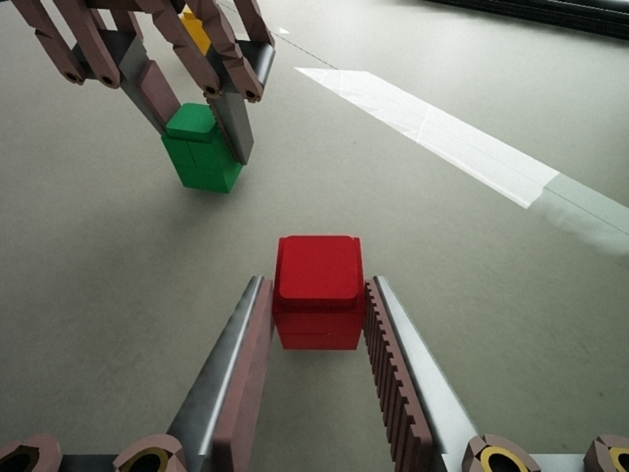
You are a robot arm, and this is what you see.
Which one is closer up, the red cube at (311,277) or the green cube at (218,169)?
The red cube.
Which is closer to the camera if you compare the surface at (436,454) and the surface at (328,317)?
The surface at (436,454).
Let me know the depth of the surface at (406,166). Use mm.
227 mm.
